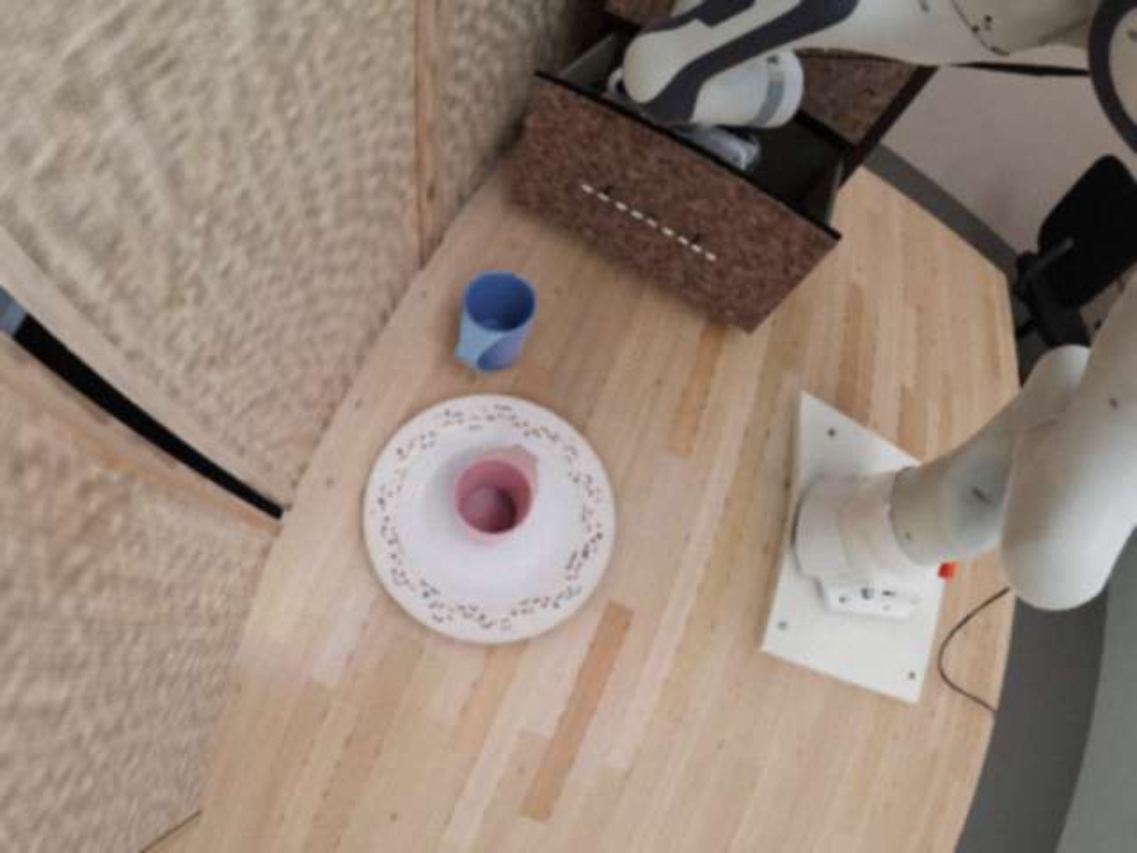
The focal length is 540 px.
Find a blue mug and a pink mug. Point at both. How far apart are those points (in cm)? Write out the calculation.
Blue mug: at (507, 311), depth: about 63.5 cm
Pink mug: at (487, 503), depth: about 57.2 cm
Difference across the image: about 22.1 cm
Depth difference = 63.5 - 57.2 = 6.3 cm
Distance = sqrt(difference across the image^2 + depth difference^2) = sqrt(22.1^2 + 6.3^2) = 23.0 cm
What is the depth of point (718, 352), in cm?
71.4
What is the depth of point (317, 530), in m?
0.536
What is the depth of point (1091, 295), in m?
1.188
